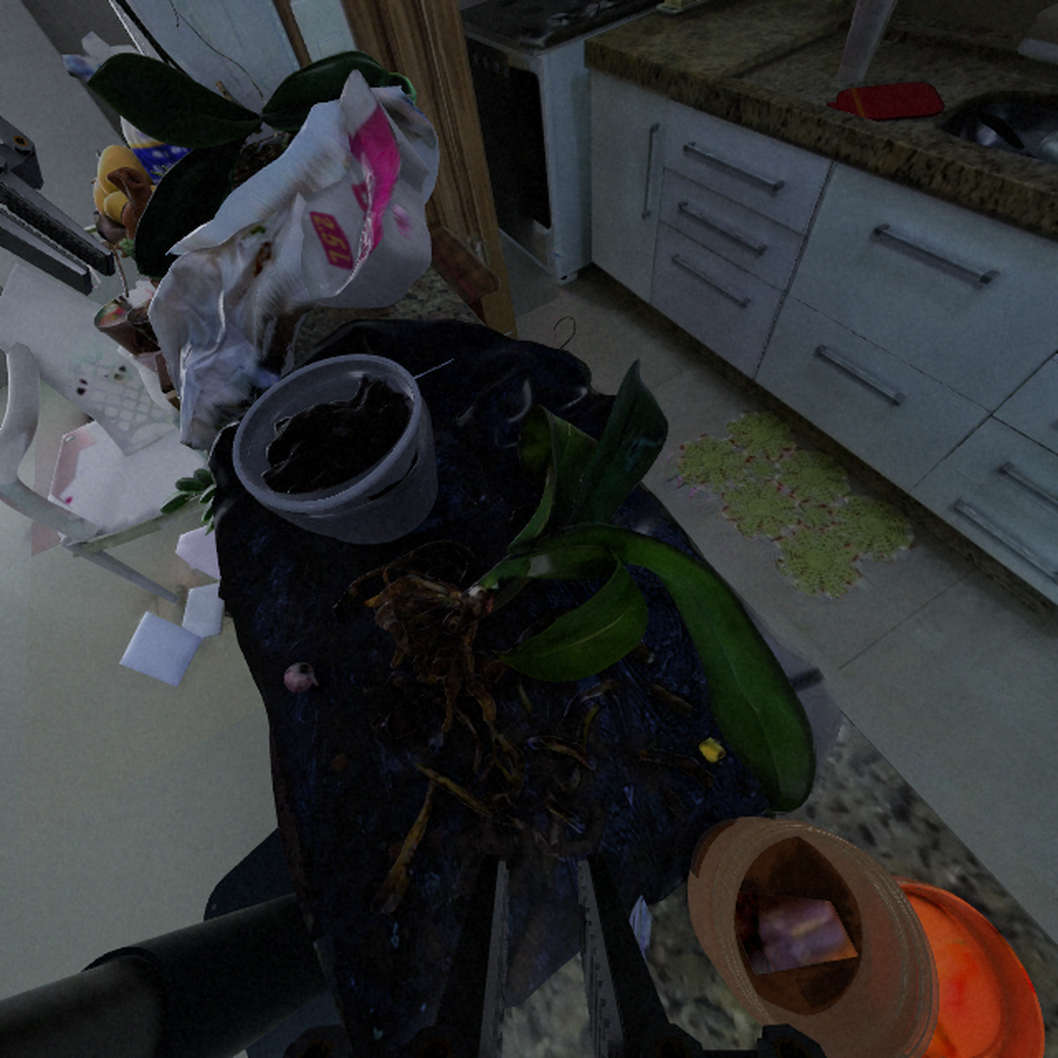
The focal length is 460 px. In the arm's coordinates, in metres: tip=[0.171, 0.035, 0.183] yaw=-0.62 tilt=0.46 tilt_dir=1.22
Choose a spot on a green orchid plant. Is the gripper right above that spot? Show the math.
Green orchid plant: at (566, 462)
Spot straight below the gripper: (573, 847)
Error right in the image: about 0.010 m
Error up in the image: about 0.268 m
Image right, in the arm's axes = (cos(yaw), sin(yaw)) = (cos(-0.62), sin(-0.62)) = (0.814, -0.581)
Image up, in the arm's axes = (-sin(yaw), cos(yaw)) = (0.581, 0.814)
Move = error right * image right + error up * image up = 0.010 * (0.814, -0.581) + 0.268 * (0.581, 0.814) = (0.164, 0.212) m
Goal = tip + move = (0.171, 0.035) + (0.164, 0.212) = (0.335, 0.247) m
Distance to move = sqrt(0.164^2 + 0.212^2) = 0.268 m
Lined up (within 0.02 m)? 0.268 >= 0.02, so no
